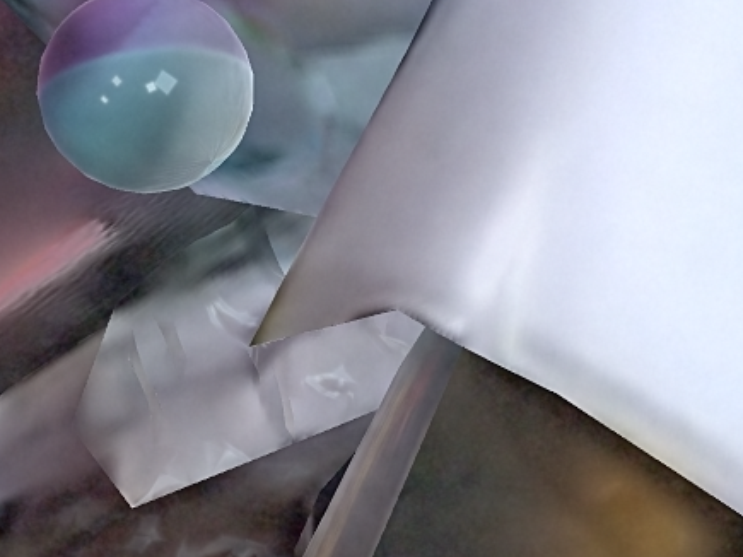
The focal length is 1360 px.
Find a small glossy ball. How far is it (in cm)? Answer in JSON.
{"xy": [183, 72], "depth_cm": 38.5}
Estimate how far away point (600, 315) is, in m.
0.279
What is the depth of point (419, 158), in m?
0.324
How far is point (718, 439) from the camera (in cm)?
26.6
